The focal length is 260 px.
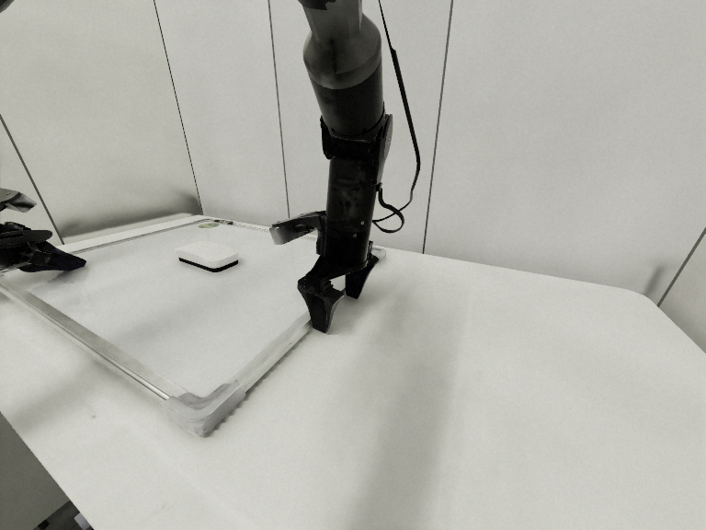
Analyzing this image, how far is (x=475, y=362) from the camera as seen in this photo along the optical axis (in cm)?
29.4

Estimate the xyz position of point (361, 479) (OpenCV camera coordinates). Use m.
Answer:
(0.006, 0.158, 0.190)

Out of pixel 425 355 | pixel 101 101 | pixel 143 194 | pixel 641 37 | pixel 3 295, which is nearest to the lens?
pixel 425 355

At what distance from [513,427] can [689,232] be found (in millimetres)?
456

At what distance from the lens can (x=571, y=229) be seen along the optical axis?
0.468m

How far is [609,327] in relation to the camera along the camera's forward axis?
355 mm

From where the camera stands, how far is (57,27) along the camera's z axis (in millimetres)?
560

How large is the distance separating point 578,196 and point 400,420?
484mm

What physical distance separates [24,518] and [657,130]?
1587mm

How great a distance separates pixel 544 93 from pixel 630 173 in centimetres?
18.4

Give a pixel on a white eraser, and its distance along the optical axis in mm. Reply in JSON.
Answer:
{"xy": [209, 259], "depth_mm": 458}

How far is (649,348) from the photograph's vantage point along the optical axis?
1.042 feet

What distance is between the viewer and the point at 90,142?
0.640 metres

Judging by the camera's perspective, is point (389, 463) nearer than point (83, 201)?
Yes

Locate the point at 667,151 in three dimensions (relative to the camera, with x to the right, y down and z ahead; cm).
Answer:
(46.1, -16.6, 37.7)

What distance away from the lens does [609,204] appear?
430mm

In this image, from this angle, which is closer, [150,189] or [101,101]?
[101,101]

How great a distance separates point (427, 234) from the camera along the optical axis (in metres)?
0.607
